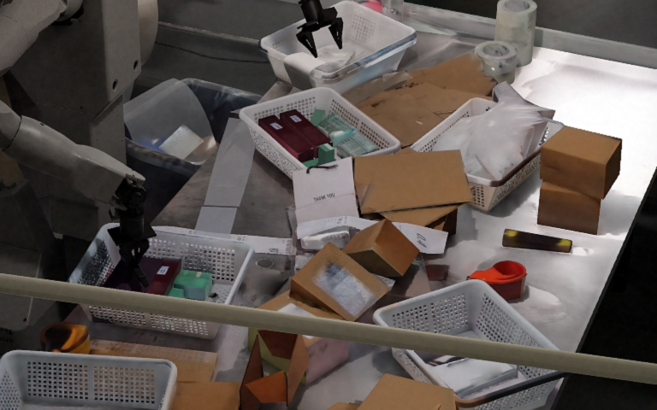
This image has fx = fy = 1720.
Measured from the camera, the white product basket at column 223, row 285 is 4.31m away.
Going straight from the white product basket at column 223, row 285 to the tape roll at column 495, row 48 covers 1.41m.
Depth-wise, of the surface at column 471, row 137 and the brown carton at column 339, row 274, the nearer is the brown carton at column 339, row 274.
